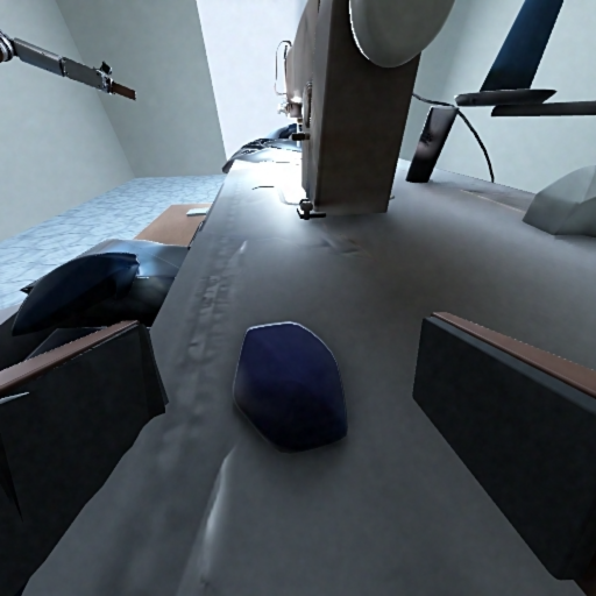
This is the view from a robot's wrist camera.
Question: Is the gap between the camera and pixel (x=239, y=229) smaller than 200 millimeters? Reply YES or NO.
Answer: NO

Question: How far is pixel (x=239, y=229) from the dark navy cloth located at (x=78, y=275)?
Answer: approx. 186 millimeters

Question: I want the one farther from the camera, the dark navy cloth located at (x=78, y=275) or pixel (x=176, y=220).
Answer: pixel (x=176, y=220)

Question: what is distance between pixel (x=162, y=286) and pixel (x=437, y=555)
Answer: approx. 325 millimeters

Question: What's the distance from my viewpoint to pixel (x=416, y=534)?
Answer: approx. 65 millimeters

